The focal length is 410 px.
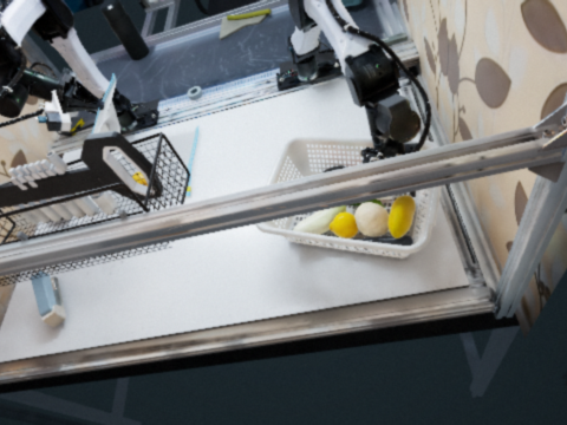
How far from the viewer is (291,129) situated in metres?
1.131

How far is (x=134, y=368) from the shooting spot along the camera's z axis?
0.931 metres

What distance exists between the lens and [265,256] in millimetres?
917

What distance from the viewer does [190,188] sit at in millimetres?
1092

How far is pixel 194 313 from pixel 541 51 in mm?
757

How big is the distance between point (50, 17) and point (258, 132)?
59.9cm

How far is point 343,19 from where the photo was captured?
0.736m

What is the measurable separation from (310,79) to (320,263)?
1.975 feet

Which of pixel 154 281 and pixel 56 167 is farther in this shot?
pixel 154 281

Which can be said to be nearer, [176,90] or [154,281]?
[154,281]

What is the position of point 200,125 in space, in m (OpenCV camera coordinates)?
(-0.256, -0.266, 1.251)

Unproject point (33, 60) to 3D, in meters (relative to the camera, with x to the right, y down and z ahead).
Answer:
(-0.876, -0.532, 1.419)

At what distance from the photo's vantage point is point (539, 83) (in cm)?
50.6

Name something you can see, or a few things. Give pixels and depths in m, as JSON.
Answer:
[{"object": "flask", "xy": [131, 32], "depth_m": 1.505}, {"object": "cream pear-shaped produce", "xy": [367, 214], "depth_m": 0.814}, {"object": "yellow elongated produce", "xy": [397, 221], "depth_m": 0.787}, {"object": "yellow lemon", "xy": [341, 223], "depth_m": 0.841}]

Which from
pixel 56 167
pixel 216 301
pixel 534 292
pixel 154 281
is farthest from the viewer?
pixel 154 281

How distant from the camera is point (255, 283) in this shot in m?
0.884

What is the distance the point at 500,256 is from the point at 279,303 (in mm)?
445

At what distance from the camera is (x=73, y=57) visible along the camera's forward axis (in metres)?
1.107
